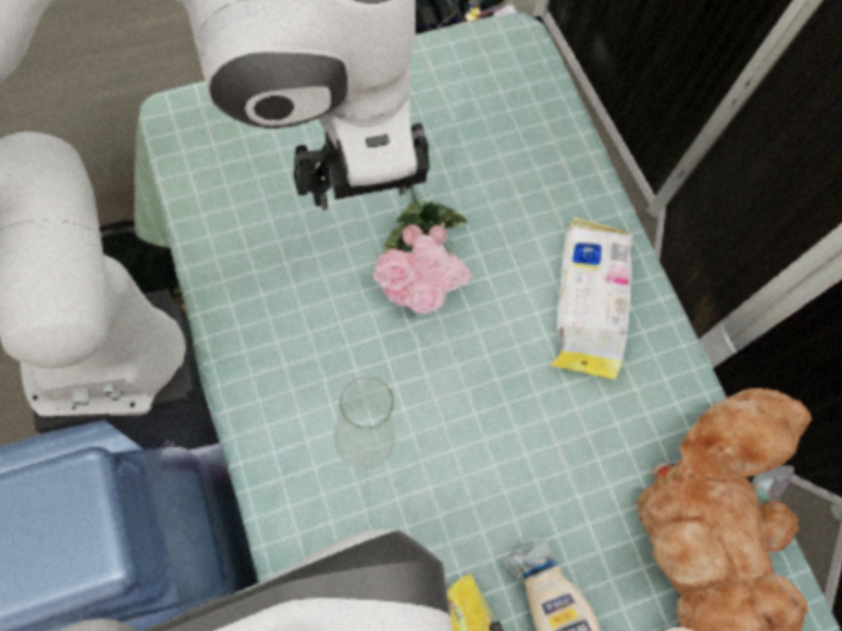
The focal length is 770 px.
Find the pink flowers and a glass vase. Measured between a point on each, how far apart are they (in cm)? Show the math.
Pink flowers: pixel (416, 273), depth ≈ 109.1 cm
Glass vase: pixel (361, 433), depth ≈ 91.1 cm
Gap across the image ≈ 21.5 cm
Depth gap = 109.1 − 91.1 = 18.0 cm
Distance = √(gap across the image² + depth gap²) = √(21.5² + 18.0²) = 28.0 cm
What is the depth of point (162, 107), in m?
1.263
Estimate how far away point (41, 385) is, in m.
1.018
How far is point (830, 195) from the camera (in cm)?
115.9
